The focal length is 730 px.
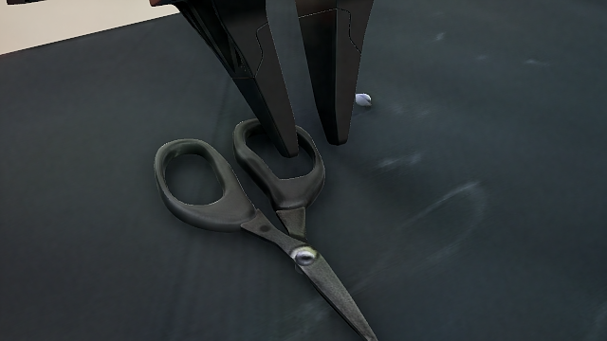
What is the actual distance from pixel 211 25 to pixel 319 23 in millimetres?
40

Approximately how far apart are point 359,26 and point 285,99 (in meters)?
0.038

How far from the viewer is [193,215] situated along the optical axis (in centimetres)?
24.7

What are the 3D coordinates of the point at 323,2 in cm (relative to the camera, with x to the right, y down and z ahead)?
(0.8, -6.2, 26.8)

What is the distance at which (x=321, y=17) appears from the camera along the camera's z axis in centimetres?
27.1

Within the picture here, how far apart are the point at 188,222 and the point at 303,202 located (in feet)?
0.132

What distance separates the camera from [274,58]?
0.834 feet

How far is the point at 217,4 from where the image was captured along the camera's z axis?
0.236 meters

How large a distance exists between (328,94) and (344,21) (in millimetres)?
28

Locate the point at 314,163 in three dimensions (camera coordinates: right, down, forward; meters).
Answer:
(0.004, -0.003, 0.271)

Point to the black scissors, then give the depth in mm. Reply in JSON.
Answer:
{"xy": [235, 220], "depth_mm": 246}

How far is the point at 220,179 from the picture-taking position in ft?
0.863

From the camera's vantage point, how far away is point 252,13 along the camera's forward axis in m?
0.246

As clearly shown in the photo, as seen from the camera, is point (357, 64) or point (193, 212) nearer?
point (193, 212)

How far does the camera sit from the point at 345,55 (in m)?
0.265

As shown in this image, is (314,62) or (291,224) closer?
(291,224)

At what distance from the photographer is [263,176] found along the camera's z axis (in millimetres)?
263
